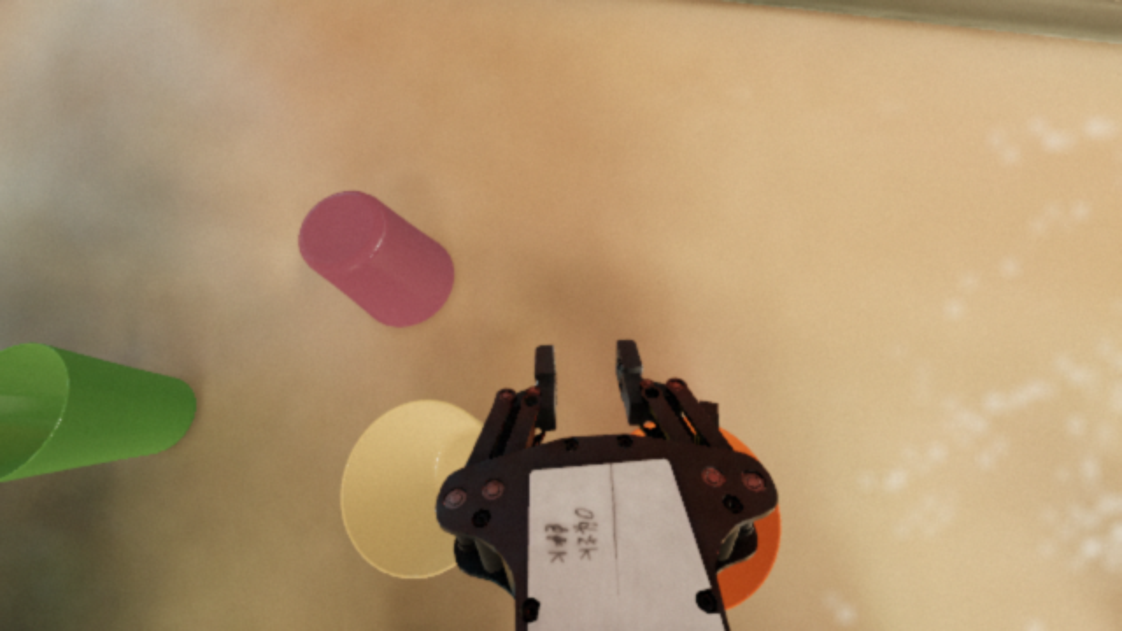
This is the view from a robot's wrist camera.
**Question:** Width of the purple plastic cup located at (x=365, y=230) greater than 80 mm?
**Answer:** nope

**Question:** need distance the green plastic cup located at (x=71, y=388) to the purple plastic cup located at (x=365, y=230)
**Answer:** 187 mm

